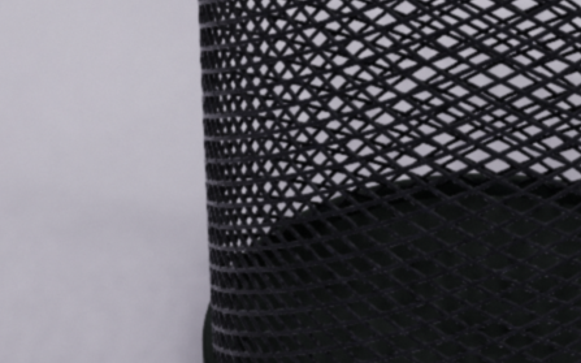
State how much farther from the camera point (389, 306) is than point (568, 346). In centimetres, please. Depth-wise, point (389, 306) exceeds point (568, 346) by 5.8 cm.
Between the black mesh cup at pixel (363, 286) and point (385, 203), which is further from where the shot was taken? Checking point (385, 203) against the black mesh cup at pixel (363, 286), the farther from the camera turns out to be the black mesh cup at pixel (363, 286).
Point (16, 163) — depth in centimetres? The depth of point (16, 163) is 43.4 cm.
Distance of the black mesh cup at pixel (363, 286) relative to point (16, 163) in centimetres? The actual distance between point (16, 163) and the black mesh cup at pixel (363, 286) is close to 7.1 cm.
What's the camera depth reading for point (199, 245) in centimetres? Measured from the camera, point (199, 245) is 41.3 cm away.
